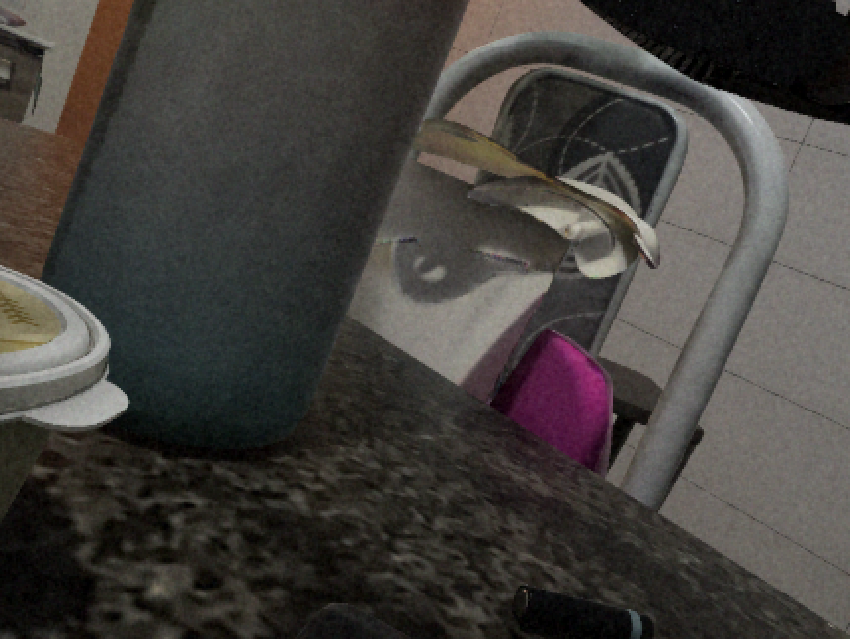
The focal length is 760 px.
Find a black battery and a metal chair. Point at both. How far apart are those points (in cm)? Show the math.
Black battery: pixel (588, 620), depth ≈ 22.0 cm
Metal chair: pixel (696, 361), depth ≈ 50.4 cm
Gap across the image ≈ 13.5 cm
Depth gap = 50.4 − 22.0 = 28.4 cm
Straight-line distance = √(gap across the image² + depth gap²) = √(13.5² + 28.4²) = 31.4 cm
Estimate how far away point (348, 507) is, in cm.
24.7
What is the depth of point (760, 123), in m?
0.53
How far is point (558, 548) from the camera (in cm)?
27.9
